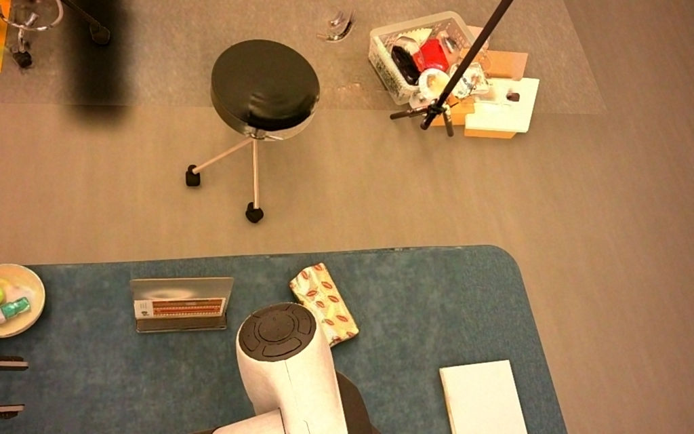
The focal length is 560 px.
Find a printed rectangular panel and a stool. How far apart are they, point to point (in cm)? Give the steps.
Printed rectangular panel: at (179, 304), depth ≈ 89.4 cm
Stool: at (260, 88), depth ≈ 150.8 cm
Difference in the image plane ≈ 49.0 cm
Depth difference = 150.8 − 89.4 = 61.4 cm
Straight-line distance = √(difference in the image plane² + depth difference²) = √(49.0² + 61.4²) = 78.6 cm
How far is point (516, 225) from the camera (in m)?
2.152
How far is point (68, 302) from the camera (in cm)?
91.2
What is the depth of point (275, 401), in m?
0.486
